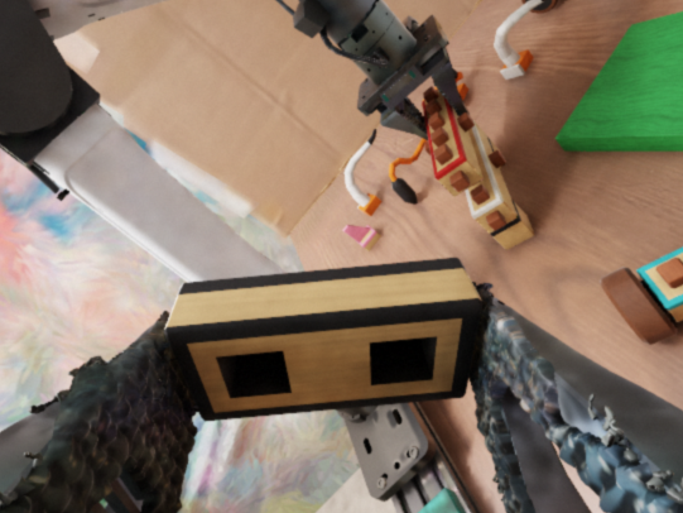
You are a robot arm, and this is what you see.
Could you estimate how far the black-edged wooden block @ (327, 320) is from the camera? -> From the lens, the black-edged wooden block @ (327, 320) is about 3.2 inches away.
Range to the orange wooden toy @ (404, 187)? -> Relative to the camera, the orange wooden toy @ (404, 187) sits at a depth of 22.8 inches.
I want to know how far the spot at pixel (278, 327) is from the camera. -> The estimated depth of the spot at pixel (278, 327) from the camera is 3.2 inches.
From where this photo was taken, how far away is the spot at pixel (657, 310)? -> Measured from the camera, the spot at pixel (657, 310) is 10.3 inches away.
